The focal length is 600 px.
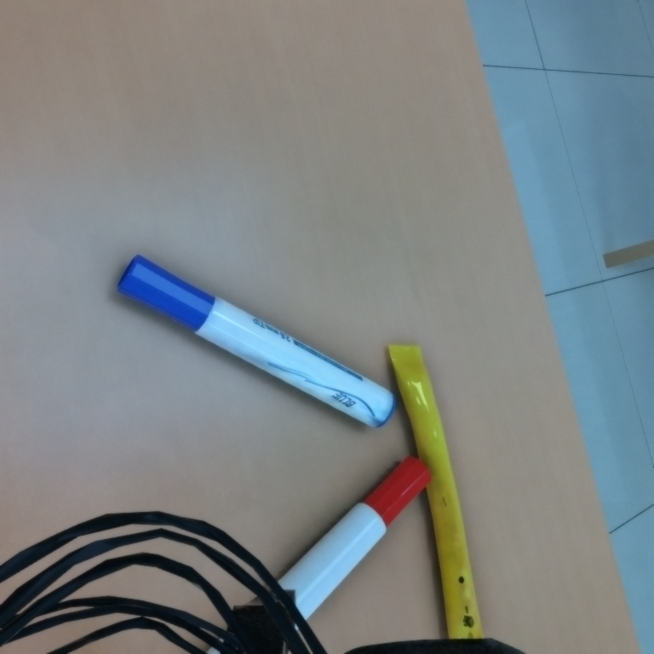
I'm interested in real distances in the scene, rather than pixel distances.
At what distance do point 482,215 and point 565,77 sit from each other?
5.237ft

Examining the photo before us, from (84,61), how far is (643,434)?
1.699m

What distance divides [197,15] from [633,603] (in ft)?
5.443

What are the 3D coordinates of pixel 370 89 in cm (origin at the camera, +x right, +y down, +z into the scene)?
(2.3, -12.5, 31.7)

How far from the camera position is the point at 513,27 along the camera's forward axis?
1603 millimetres

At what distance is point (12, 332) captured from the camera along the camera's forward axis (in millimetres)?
211

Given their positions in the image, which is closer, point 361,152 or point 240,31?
point 240,31

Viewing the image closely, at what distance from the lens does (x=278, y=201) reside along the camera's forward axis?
0.905 ft

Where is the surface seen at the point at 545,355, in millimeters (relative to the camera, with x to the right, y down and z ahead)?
(128, 17, 353)

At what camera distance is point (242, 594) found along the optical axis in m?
0.237

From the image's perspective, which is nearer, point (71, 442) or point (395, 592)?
point (71, 442)

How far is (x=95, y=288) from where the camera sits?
0.228 meters

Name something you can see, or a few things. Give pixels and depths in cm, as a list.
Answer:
- red capped pen [369,525]: 25.3 cm

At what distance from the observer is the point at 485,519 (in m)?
0.309

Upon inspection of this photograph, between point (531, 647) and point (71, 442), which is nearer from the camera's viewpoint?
point (71, 442)

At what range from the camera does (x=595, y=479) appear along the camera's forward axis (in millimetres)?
1472

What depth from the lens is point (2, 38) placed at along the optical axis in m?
0.225

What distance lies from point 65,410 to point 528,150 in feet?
5.072
